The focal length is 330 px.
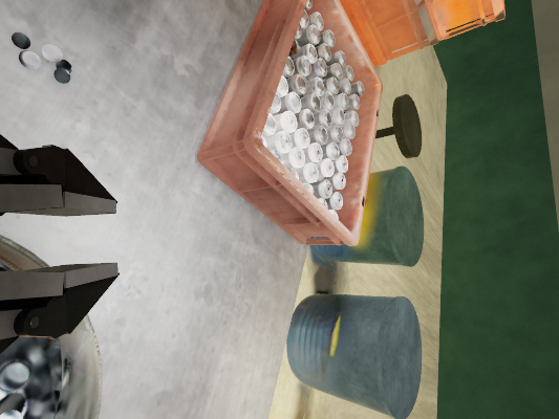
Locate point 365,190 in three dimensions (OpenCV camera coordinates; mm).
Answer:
(164, -37, 648)

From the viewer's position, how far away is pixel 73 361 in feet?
0.718

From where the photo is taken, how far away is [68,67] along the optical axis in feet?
1.157

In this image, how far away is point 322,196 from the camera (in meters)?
0.596

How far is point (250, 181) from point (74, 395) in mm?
357

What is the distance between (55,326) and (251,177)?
15.96 inches

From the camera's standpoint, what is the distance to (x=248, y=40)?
1.895ft

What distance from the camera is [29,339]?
0.690 ft

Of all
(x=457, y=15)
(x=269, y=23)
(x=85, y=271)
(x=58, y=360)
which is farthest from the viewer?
(x=457, y=15)

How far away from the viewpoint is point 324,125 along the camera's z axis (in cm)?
61.8

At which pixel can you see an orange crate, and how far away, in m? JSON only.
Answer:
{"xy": [396, 21], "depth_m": 0.734}

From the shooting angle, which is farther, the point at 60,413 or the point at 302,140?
the point at 302,140

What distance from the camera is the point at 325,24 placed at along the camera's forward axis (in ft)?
2.172

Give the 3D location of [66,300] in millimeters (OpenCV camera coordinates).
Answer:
(-77, 33, 116)

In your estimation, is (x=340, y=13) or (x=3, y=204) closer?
(x=3, y=204)

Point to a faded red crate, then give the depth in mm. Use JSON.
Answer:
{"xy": [237, 167], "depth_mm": 487}

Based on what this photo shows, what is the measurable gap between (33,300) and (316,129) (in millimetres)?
537

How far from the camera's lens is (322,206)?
519mm

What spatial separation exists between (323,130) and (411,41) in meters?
0.358
